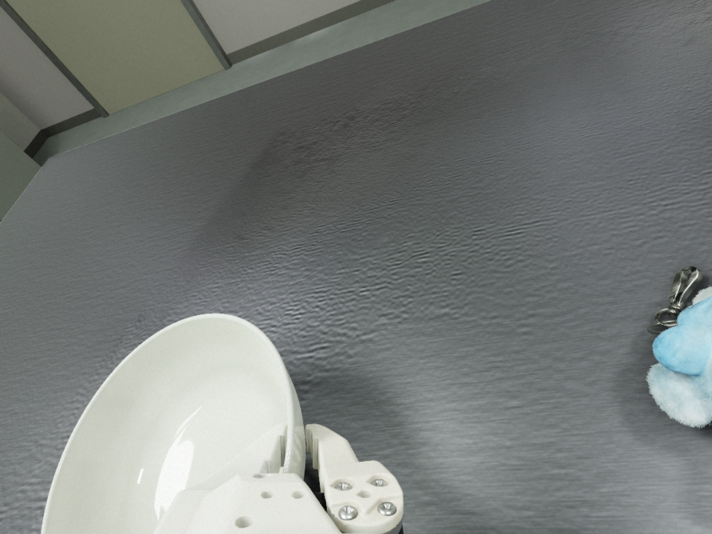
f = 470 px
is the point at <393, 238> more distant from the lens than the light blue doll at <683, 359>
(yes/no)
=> yes
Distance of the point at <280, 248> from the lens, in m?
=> 0.346 metres
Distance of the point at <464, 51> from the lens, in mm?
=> 414 millimetres
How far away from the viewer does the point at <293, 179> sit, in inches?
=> 15.6 inches
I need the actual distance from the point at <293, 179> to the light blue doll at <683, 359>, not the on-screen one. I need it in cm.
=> 30.3 centimetres
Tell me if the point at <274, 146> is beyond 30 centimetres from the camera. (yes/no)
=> yes
